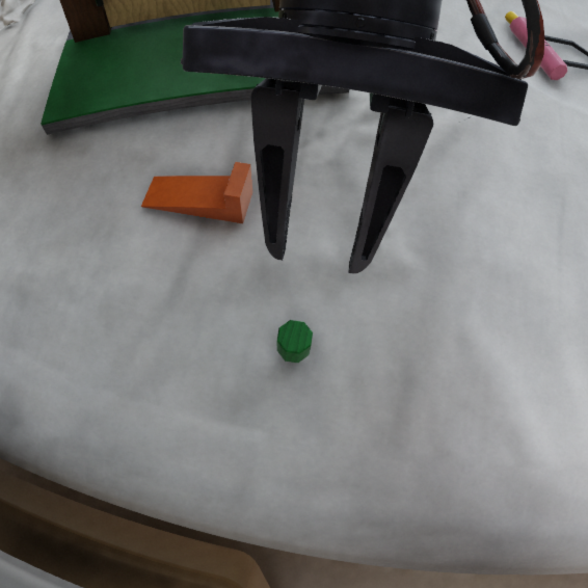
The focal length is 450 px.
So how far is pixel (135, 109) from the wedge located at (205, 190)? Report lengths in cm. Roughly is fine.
11 cm
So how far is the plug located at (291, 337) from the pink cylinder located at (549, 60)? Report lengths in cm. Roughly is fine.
38 cm
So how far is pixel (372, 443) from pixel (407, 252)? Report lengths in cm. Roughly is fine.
12 cm
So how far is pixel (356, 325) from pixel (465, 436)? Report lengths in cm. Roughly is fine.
9 cm
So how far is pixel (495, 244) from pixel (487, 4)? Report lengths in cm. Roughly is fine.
35 cm
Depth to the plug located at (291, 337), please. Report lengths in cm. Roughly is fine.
22 cm
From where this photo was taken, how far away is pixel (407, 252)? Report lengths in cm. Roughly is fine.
28 cm
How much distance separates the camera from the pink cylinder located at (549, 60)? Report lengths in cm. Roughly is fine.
35 cm
